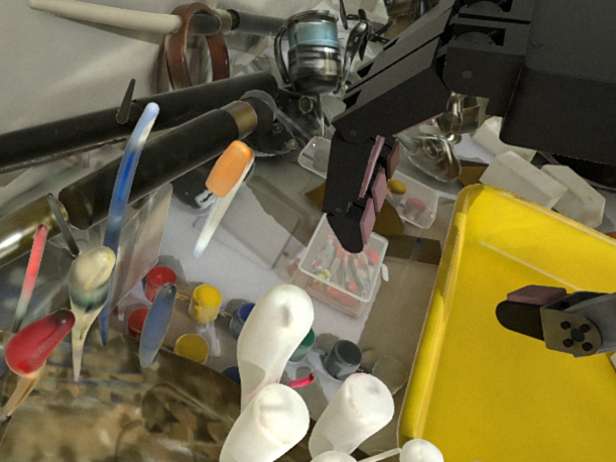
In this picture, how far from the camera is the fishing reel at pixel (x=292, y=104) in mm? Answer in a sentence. The distance between the lens and the fishing reel at pixel (x=292, y=104) is 475 millimeters.
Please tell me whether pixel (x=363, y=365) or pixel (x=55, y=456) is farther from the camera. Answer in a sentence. Between pixel (x=363, y=365) and pixel (x=55, y=456), the object deeper in the scene is pixel (x=363, y=365).
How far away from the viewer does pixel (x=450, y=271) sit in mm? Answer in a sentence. Judging by eye, pixel (x=450, y=271) is 354 millimeters from the camera.
